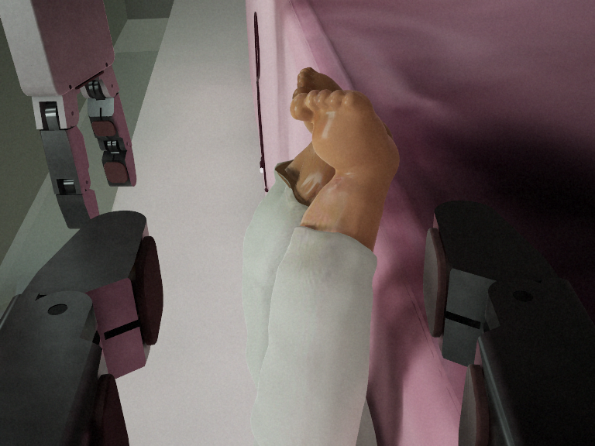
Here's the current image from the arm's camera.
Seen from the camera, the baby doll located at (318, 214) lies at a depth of 27 cm.
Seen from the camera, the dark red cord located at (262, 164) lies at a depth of 185 cm.
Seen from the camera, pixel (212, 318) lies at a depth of 153 cm.
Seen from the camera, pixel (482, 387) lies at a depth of 13 cm.
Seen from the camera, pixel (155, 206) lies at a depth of 200 cm.
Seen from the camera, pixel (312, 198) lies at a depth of 32 cm.
